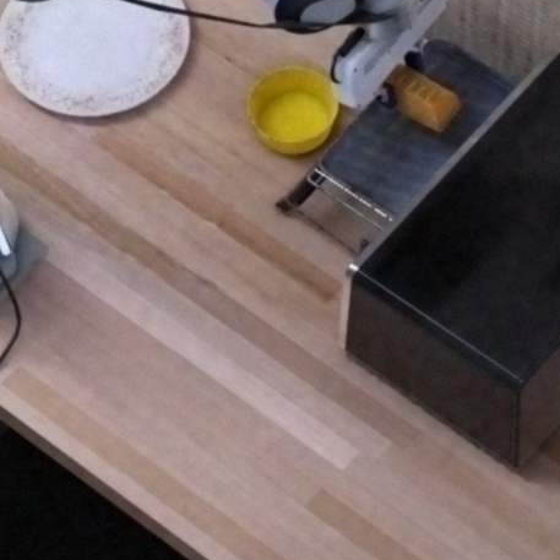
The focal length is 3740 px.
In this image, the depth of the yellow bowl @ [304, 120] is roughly 4.85 meters.
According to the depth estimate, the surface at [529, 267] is 4.47 meters from the camera.
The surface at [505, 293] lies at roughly 4.45 meters from the camera.
